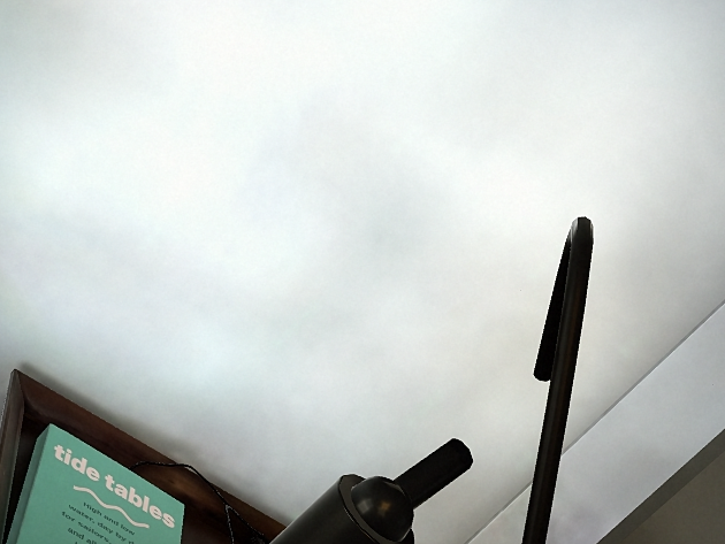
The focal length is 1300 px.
Quick one: depth of the black power cord at column 257, row 542? Round it. -> It's roughly 4ft from the lens.
I'd like to know the distance between the spot at column 345, row 295 and the black power cord at column 257, row 542. Round it. -> Somewhere around 1ft.
distance from camera to the spot at column 65, row 152? Round it. -> I'd estimate 4ft.
Less than 6ft between the lens and the spot at column 345, row 295? Reply YES or NO. -> YES
what is distance of the spot at column 352, row 185 to the camera
Round it. -> It's 4ft away.
What is the direct line distance between the spot at column 65, row 152 and the spot at column 352, row 185? Round it. -> roughly 1ft
Does the spot at column 180, row 201 sit beyond the 9ft mark from the camera? Reply YES or NO. -> NO
How much distance separates the camera from the spot at column 334, row 132? Round it. -> About 4ft from the camera.
